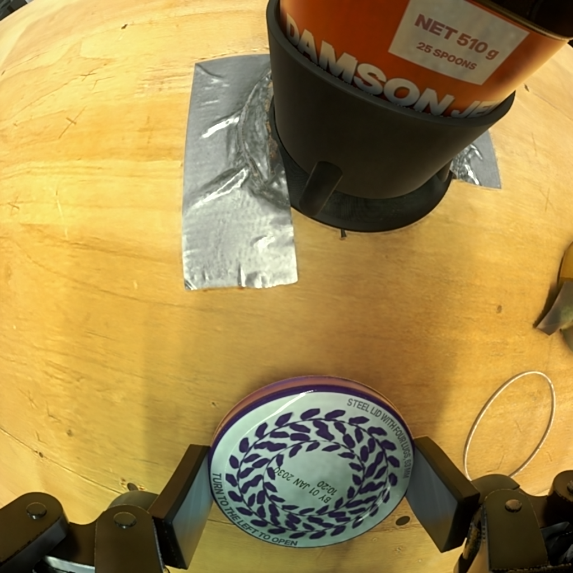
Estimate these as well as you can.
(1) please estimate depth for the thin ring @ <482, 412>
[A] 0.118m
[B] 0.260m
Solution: A
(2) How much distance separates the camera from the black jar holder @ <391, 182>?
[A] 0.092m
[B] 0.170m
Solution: A
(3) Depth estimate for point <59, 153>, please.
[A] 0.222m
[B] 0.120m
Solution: B
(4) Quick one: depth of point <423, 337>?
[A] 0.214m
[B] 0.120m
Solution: B
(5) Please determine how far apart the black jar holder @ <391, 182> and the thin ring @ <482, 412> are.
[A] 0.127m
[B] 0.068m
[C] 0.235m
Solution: A
